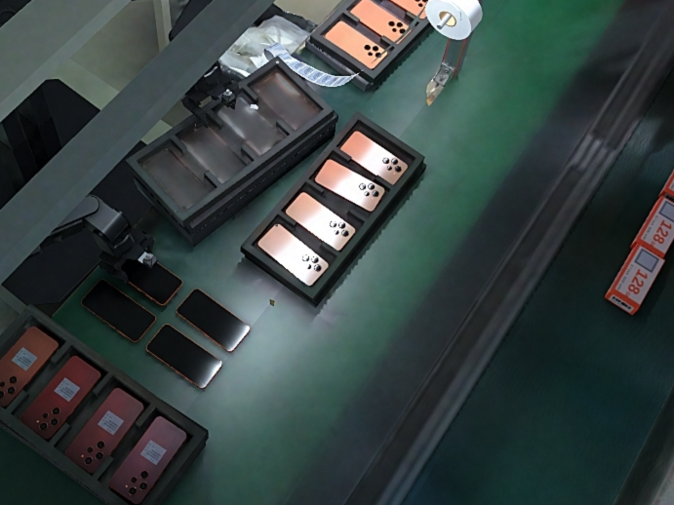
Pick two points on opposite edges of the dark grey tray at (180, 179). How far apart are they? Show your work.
Actual size ≈ 48.7 cm
Edge pixels: (153, 194), (305, 82)
Apparent size = √((305 - 153)² + (194 - 82)²) = 189 px
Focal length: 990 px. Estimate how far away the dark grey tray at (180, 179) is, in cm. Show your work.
Depth = focal length × actual size / apparent size = 990 × 48.7 / 189 = 255.1 cm
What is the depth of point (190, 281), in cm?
237.8
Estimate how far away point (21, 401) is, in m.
2.039
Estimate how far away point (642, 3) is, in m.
2.967
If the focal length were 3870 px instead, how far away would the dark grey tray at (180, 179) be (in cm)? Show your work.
Depth = focal length × actual size / apparent size = 3870 × 48.7 / 189 = 997.2 cm
